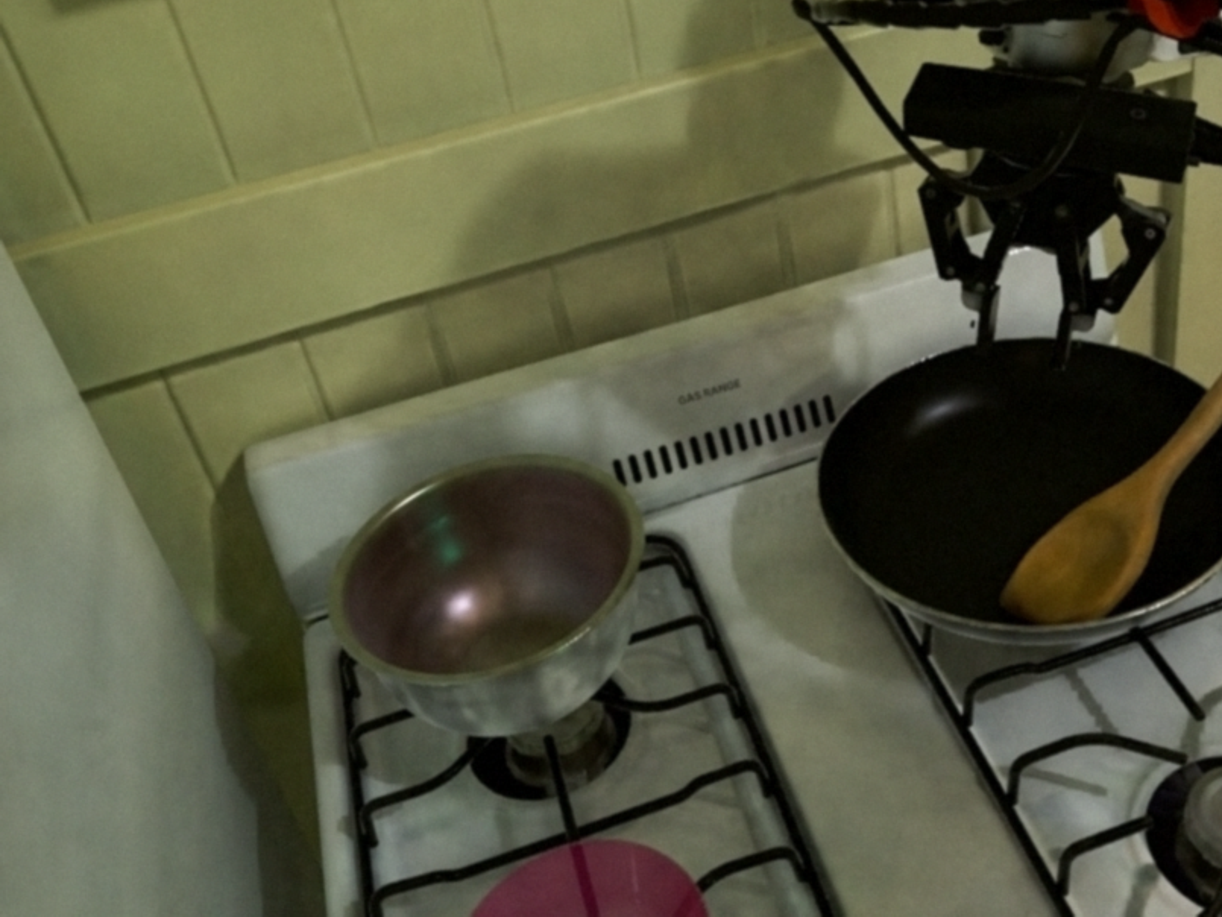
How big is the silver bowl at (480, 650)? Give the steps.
Physical span ≈ 17.1 cm
Edge pixels: (393, 695), (611, 476)
Span in the image = sqrt((611 - 393)^2 + (695 - 476)^2) = 309 px
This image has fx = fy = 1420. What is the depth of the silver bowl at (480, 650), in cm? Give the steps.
Distance from the camera = focal length * physical span / span in the image = 1420 * 17.1 / 309 = 78.6 cm
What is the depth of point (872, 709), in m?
0.822
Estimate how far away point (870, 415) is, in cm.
94.7
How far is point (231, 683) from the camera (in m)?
1.038
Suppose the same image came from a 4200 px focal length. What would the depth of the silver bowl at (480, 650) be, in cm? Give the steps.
Distance from the camera = focal length * physical span / span in the image = 4200 * 17.1 / 309 = 232.4 cm
